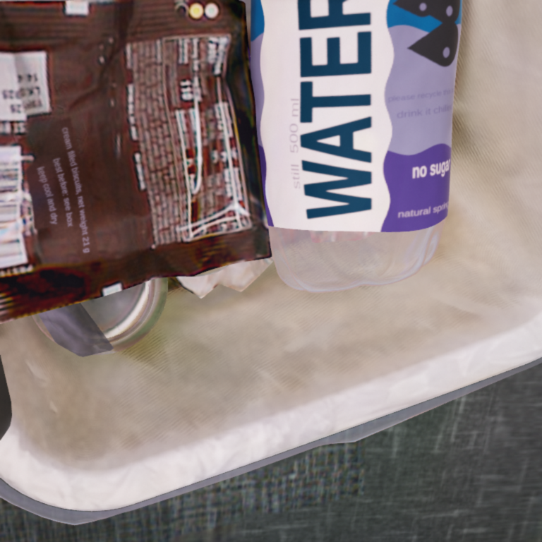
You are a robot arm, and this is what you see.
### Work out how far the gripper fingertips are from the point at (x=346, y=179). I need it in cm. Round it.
13

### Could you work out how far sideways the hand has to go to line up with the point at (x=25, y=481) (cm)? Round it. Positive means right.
-8

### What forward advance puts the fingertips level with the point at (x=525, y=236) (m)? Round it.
0.14

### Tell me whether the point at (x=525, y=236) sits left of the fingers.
no

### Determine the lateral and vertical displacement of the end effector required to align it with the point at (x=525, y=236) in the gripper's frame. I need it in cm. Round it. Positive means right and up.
9, -3

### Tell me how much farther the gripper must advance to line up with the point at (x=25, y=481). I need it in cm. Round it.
9

